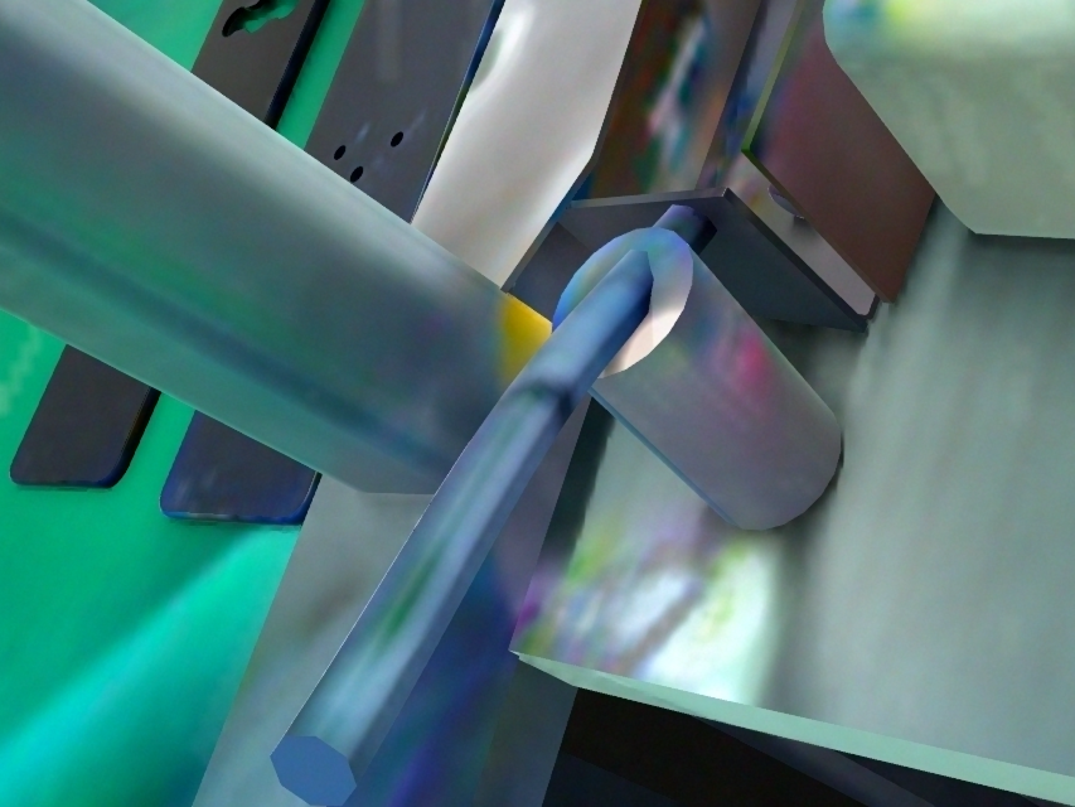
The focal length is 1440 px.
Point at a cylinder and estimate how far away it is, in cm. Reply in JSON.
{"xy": [765, 420], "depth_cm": 26.7}
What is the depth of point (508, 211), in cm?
31.8
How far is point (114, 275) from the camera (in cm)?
24.1
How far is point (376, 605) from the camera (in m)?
0.18
